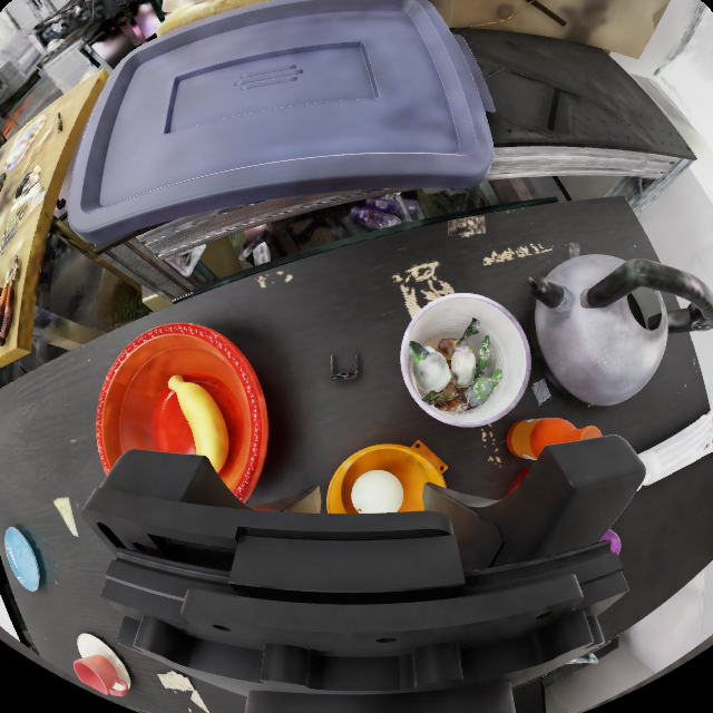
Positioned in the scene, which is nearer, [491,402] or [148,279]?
[491,402]

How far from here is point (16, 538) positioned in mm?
266

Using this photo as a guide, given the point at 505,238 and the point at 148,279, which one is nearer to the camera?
the point at 505,238

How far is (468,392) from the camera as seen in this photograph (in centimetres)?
22.5

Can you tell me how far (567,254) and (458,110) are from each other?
0.184 meters

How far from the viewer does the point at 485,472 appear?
0.265 m

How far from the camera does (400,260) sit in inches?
12.21

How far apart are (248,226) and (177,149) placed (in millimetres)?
107

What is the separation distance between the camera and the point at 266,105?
0.227 meters

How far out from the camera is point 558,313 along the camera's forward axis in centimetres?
23.3

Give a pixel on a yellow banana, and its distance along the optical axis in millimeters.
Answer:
(206, 427), 256 millimeters

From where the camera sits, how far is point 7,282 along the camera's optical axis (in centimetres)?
31.9

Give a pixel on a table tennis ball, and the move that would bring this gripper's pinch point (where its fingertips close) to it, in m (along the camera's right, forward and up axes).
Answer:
(378, 495), offset (0.008, 0.072, -0.033)

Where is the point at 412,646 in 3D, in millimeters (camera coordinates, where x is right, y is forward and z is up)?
(7, 32, -37)

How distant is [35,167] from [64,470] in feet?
1.911

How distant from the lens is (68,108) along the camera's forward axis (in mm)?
436

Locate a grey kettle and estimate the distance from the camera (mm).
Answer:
(584,348), 220 mm

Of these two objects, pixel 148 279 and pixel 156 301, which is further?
pixel 156 301

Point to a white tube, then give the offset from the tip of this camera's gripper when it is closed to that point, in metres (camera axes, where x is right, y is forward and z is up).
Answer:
[694,433], offset (0.352, 0.072, -0.017)

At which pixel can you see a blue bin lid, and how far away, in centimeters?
(197,121), 22.2 centimeters

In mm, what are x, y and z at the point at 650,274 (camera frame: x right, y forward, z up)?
(182, 152, 51)

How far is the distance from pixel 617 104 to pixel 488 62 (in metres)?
0.185
